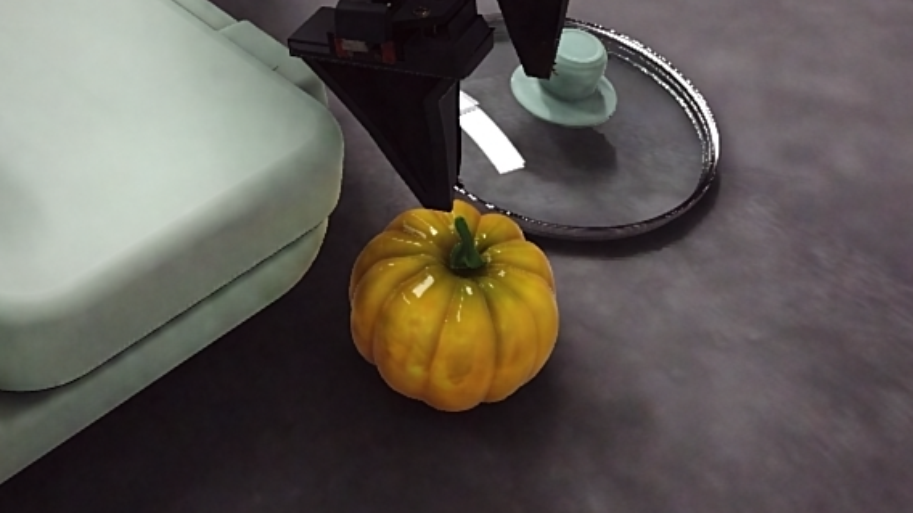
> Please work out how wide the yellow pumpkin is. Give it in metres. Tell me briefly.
The yellow pumpkin has a width of 0.076 m.
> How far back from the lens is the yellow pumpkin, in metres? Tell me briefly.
The depth at the yellow pumpkin is 0.566 m.
